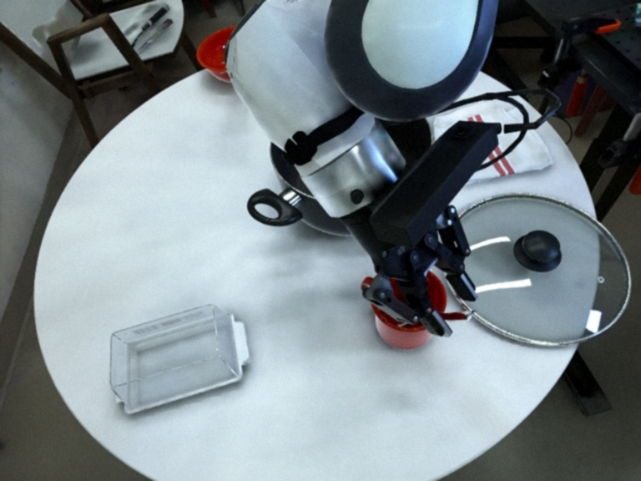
[request] What's the depth of the clear butter dish located at (239, 343) in this frame?
[reply] approx. 595 mm
[request] Depth estimate for the clear dish cover located at (190, 347), please.
[reply] approx. 536 mm
[request] Measure the clear dish cover located at (190, 347) to the spot at (155, 15), straight line.
[reply] approx. 1657 mm
[request] Does the camera see the spot at (367, 189) from a shorter distance than the spot at (45, 199)?
[reply] yes
